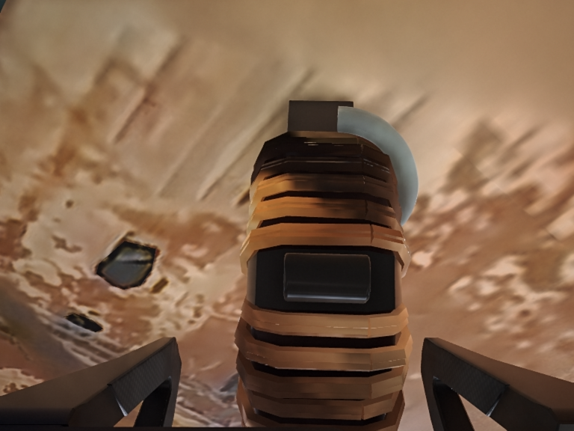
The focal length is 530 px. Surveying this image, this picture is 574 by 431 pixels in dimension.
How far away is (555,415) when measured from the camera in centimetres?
9.4

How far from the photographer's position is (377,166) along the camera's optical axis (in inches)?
5.98

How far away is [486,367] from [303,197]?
63 millimetres

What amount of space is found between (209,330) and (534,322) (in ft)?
0.573

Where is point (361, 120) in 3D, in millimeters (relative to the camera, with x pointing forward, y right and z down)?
(159, 22, -28)

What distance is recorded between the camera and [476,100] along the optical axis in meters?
0.208

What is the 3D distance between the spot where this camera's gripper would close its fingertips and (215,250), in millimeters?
100

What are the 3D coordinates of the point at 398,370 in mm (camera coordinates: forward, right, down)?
(136, 29, 40)

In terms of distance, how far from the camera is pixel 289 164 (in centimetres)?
15.1

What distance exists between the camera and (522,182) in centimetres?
22.9

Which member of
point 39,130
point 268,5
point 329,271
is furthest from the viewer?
point 39,130

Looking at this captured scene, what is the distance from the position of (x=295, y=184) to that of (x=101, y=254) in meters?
0.155

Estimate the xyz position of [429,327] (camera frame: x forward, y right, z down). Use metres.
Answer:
(0.285, 0.077, 0.060)

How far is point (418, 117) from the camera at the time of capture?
21.3 centimetres

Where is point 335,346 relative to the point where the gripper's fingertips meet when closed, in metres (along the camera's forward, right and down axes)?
(-0.038, 0.008, -0.012)

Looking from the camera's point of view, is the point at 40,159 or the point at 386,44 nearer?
the point at 386,44

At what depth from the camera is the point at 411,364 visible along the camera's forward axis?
30.4cm

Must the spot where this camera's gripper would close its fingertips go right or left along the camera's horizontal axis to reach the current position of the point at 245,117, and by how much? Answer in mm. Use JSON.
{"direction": "left", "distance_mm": 21}

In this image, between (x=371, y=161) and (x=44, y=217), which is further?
(x=44, y=217)

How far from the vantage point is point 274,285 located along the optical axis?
13.4 centimetres

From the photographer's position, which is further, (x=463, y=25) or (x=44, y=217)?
(x=44, y=217)

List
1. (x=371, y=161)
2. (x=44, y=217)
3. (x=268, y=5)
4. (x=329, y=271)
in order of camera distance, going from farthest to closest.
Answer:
(x=44, y=217) → (x=268, y=5) → (x=371, y=161) → (x=329, y=271)

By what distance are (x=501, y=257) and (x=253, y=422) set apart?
0.163m

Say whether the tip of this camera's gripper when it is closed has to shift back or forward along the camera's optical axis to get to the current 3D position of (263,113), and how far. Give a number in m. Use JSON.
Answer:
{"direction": "forward", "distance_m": 0.043}

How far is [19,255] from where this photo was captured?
0.872ft

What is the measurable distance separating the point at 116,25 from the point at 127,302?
14.7 cm
